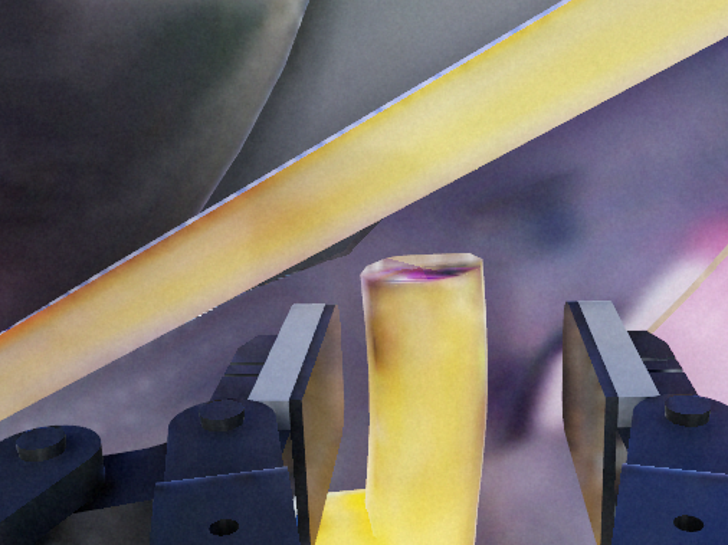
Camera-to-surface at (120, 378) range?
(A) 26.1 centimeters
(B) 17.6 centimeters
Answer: B
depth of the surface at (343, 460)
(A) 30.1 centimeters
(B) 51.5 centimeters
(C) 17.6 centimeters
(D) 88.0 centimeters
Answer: C
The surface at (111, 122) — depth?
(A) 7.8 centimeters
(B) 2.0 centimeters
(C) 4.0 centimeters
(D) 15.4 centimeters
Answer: D
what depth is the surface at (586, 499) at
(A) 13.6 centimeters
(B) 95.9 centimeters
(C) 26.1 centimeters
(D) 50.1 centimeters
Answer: A
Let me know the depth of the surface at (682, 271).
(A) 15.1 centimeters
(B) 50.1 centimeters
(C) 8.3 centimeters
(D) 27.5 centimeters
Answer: A
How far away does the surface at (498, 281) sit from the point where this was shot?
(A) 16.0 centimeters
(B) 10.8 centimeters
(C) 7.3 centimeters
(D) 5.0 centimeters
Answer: A
